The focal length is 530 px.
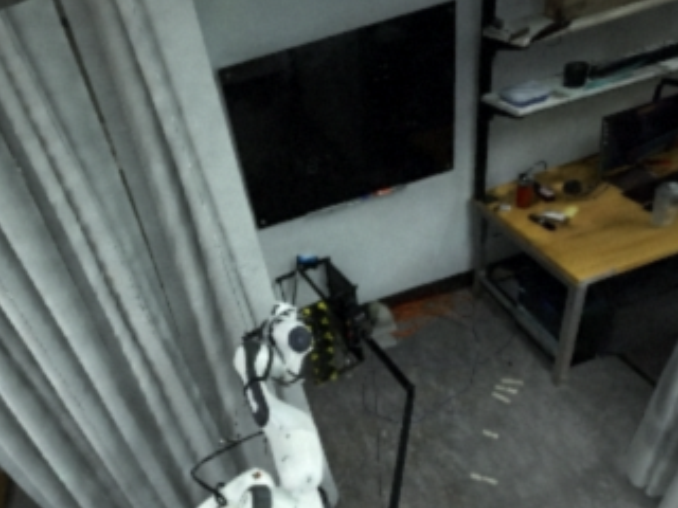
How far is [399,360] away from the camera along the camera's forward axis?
3.395 metres

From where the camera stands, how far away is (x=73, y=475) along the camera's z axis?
1.572m

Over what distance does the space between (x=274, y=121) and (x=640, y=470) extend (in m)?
2.351

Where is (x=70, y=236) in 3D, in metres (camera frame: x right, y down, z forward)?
(-0.699, -0.048, 1.294)

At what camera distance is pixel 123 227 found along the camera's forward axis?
1.439m

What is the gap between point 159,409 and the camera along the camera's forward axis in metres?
1.694

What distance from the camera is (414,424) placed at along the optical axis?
3.013m

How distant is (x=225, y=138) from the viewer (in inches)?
58.02

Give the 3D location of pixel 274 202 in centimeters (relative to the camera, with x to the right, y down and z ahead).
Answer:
(-37.4, -28.1, 292.6)

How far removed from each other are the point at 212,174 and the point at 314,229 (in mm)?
1718

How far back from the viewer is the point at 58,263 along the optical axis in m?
1.396

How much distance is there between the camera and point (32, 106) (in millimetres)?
1129

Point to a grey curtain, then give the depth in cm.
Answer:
(136, 413), 177.5 cm

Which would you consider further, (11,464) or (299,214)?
(299,214)

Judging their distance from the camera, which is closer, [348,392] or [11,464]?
[11,464]

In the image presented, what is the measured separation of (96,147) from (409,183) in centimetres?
209.6

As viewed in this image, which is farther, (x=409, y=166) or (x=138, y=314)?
(x=409, y=166)

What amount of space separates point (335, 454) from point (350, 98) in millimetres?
1889
